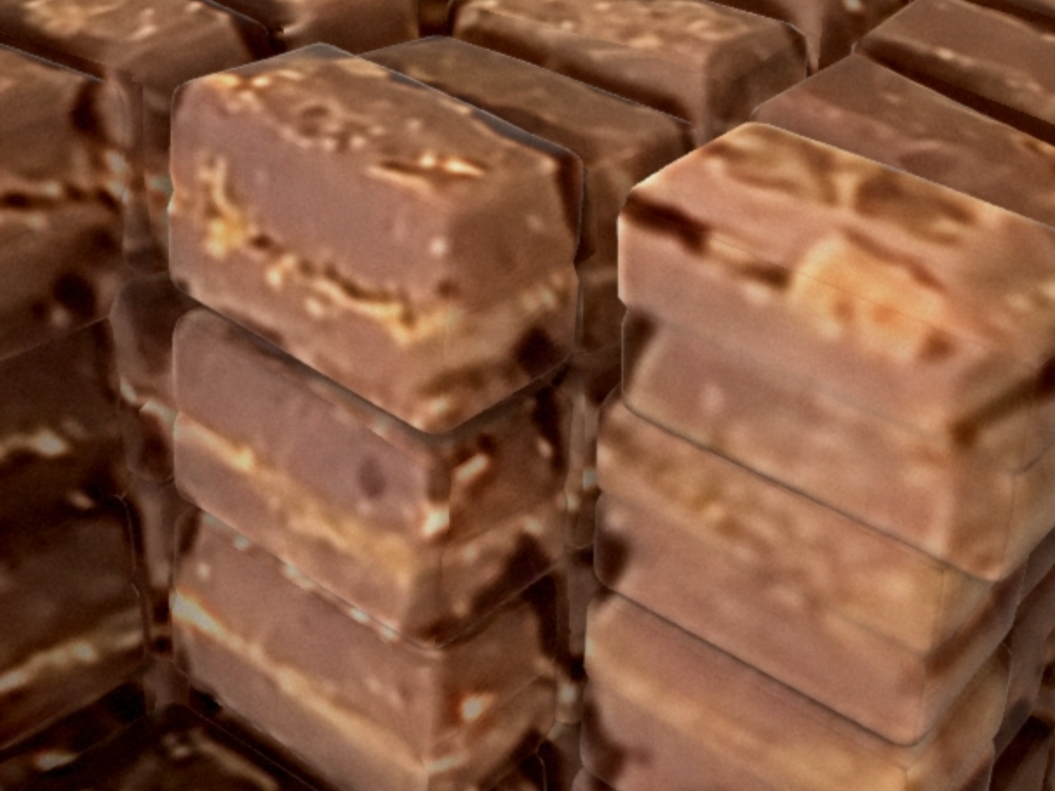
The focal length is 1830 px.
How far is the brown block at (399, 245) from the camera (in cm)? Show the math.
Real span ≈ 5.9 cm
Endpoints: (170, 141), (574, 326)
Span in the image = √((574 - 170)² + (326 - 141)²) = 444 px
Depth = focal length · real span / span in the image = 1830 · 5.9 / 444 = 24.3 cm
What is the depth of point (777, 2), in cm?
28.4
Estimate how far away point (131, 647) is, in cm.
27.3
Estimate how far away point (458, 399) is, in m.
0.23
